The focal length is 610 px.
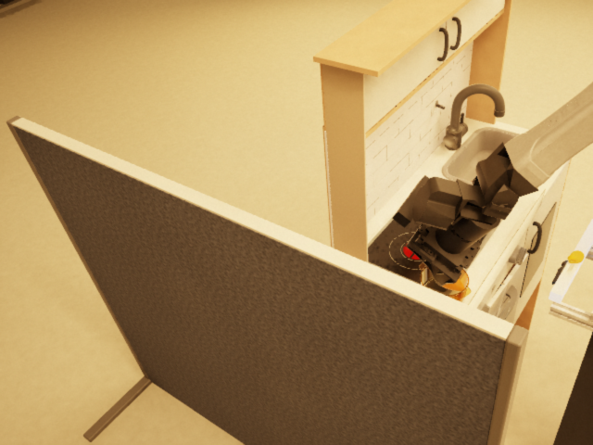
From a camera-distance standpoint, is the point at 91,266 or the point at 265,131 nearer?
the point at 91,266

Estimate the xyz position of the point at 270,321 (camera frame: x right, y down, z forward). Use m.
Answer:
(-0.046, 0.171, 1.053)

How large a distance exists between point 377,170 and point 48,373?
1.291 metres

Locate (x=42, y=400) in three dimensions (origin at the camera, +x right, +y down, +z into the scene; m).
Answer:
(-0.763, 0.535, 1.824)

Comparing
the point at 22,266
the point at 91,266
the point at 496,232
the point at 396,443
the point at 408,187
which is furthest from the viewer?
the point at 22,266

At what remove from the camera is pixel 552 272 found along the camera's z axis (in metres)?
2.040

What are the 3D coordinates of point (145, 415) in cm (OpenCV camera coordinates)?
(-43.7, 55.7, 175.3)

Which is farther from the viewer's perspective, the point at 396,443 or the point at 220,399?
the point at 220,399

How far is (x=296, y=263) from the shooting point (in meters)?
0.875

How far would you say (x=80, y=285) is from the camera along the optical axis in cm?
219.2

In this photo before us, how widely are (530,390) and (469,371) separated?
105.6 centimetres

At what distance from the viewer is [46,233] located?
2438 mm

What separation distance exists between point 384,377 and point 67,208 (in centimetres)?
78.1

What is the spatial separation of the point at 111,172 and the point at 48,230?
1.552 meters

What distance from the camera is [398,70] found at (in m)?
1.018

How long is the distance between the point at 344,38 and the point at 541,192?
2.000 feet

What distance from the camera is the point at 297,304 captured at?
0.952 m

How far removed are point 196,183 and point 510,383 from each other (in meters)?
2.023

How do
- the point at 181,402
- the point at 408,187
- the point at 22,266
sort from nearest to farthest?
the point at 408,187
the point at 181,402
the point at 22,266

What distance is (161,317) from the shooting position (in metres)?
1.392

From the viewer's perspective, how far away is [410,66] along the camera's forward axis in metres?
1.047

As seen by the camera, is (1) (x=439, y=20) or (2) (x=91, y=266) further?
(2) (x=91, y=266)

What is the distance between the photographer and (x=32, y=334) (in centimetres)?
203.1
